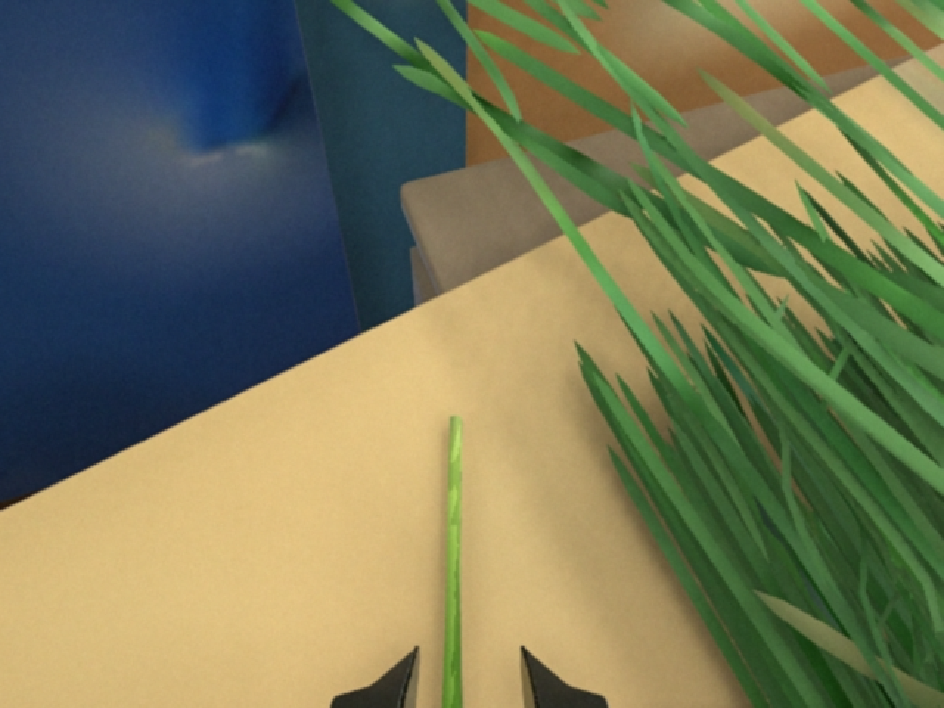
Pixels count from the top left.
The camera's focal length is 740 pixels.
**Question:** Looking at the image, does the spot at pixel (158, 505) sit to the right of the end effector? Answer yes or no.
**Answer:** No

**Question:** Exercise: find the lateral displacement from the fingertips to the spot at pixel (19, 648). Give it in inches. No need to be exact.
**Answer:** 4 to the left

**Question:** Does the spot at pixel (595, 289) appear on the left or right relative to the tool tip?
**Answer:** right

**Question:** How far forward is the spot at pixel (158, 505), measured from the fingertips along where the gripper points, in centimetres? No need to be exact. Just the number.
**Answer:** 4

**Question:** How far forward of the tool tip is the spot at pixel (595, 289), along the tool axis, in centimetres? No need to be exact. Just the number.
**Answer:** 8

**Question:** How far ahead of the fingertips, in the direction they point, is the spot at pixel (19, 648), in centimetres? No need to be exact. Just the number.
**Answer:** 2

